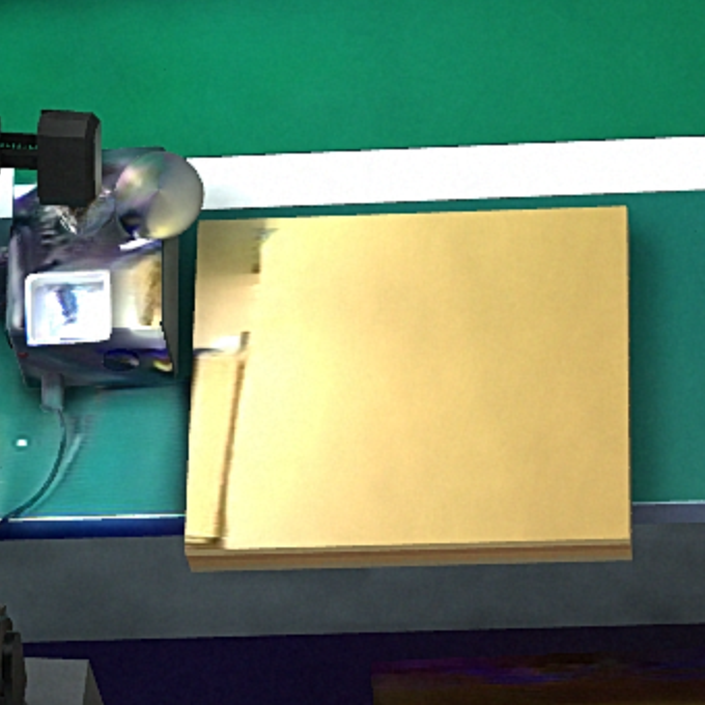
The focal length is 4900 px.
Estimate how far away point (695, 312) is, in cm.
356.5
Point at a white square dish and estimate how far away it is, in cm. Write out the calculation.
Pixel: (54, 312)
Opposite edges: (24, 307), (109, 307)
Apparent size = 109 - 24 = 85 px
Real size ≈ 6.1 cm
Depth = focal length * real size / apparent size = 4900 * 6.1 / 85 = 351.6 cm
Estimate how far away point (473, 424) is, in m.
3.497
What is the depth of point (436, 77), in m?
3.694
